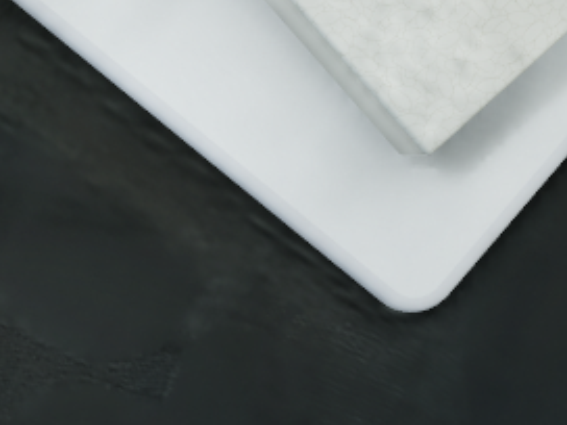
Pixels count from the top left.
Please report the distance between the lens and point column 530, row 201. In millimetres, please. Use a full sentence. From the viewpoint of this photo, point column 530, row 201 is 207 millimetres away.
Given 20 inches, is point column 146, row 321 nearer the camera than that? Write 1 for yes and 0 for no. 1
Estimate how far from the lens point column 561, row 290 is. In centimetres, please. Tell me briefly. Point column 561, row 290 is at a depth of 20.9 centimetres.
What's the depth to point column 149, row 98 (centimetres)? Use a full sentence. From the viewpoint of this photo, point column 149, row 98 is 19.1 centimetres away.
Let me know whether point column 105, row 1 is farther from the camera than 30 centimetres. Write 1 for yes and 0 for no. 0
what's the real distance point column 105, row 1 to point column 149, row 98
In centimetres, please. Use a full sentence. The estimated distance from point column 149, row 98 to point column 105, row 1 is 2.0 centimetres.
